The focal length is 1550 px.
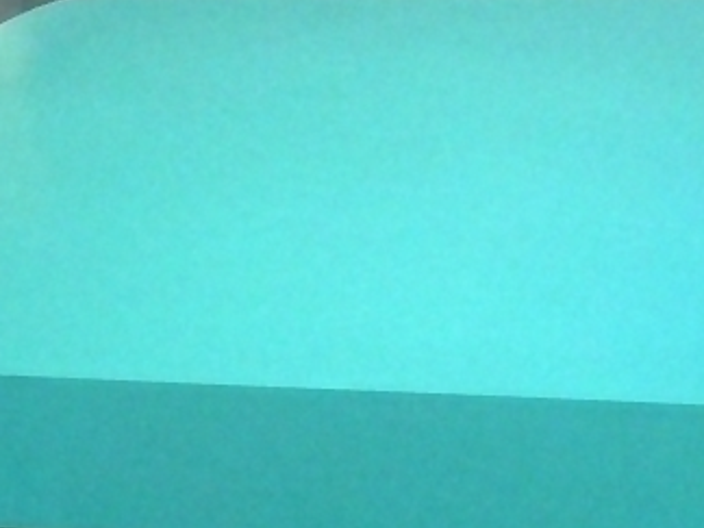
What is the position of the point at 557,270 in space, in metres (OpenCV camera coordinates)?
(0.013, 0.000, 0.101)

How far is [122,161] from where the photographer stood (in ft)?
0.41

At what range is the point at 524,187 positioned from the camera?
0.372 feet

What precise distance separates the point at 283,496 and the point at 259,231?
2.3 centimetres

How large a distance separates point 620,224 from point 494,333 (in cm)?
1.7

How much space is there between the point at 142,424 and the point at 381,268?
0.02 m

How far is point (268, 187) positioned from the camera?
0.12m

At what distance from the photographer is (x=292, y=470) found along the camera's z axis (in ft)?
0.31

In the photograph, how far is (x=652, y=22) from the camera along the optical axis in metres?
0.15

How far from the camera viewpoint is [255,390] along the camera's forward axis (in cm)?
9.2

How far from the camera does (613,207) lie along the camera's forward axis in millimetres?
109

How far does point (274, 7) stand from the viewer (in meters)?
0.16

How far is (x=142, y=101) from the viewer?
13.8cm

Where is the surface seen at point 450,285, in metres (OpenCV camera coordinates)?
(0.006, 0.001, 0.100)

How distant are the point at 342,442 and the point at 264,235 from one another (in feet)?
0.07

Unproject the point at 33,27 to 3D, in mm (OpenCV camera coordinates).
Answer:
(-33, -24, 163)

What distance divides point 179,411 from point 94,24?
0.248 feet

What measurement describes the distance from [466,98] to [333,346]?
4.3 centimetres
